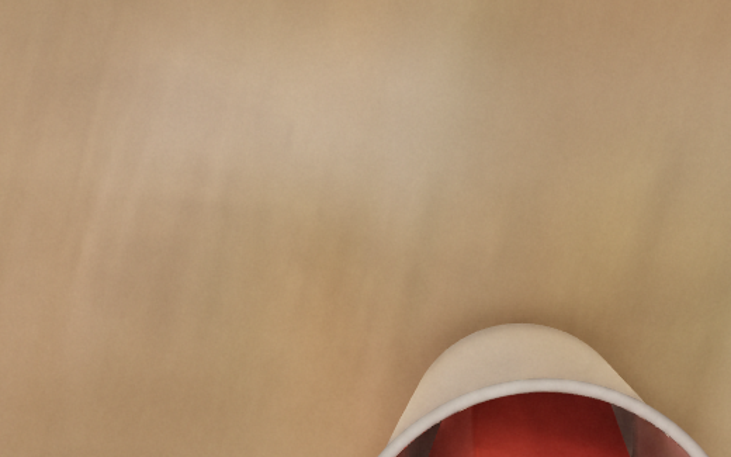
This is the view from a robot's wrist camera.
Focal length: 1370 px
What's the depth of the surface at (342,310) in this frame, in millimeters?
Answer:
341
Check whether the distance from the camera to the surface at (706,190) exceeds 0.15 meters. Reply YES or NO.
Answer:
YES
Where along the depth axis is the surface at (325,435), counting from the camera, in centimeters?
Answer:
34.6
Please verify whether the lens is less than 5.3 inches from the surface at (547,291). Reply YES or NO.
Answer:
NO
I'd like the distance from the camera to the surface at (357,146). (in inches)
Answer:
13.1
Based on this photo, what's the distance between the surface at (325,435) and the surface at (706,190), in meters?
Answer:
0.113
